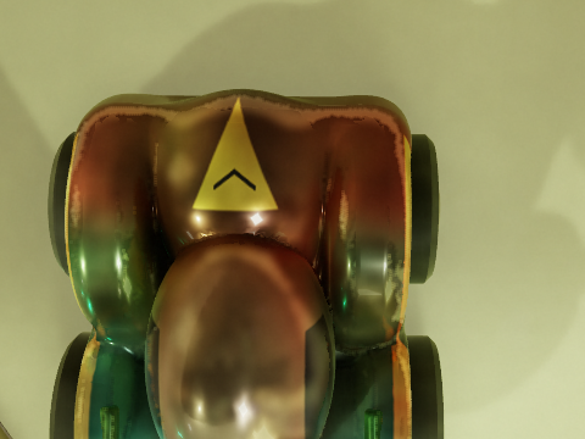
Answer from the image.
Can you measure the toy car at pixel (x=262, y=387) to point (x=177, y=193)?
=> ~3.0 centimetres
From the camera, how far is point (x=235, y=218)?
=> ~11.9 centimetres
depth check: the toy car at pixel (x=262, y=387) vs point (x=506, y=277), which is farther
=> point (x=506, y=277)
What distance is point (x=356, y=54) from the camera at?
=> ~14.3 centimetres
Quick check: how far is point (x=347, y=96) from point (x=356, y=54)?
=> ~1.5 centimetres
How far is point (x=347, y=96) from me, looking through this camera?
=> ~13.2 centimetres
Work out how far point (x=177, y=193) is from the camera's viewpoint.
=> ~12.1 centimetres
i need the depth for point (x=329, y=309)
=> ~12.9 centimetres
